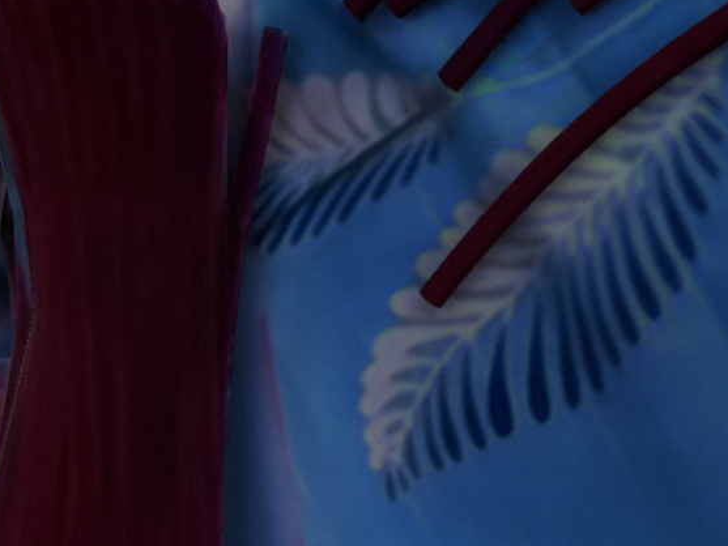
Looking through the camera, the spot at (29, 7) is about twenty centimetres away.
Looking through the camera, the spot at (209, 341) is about twenty-one centimetres away.
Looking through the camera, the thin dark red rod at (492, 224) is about nineteen centimetres away.
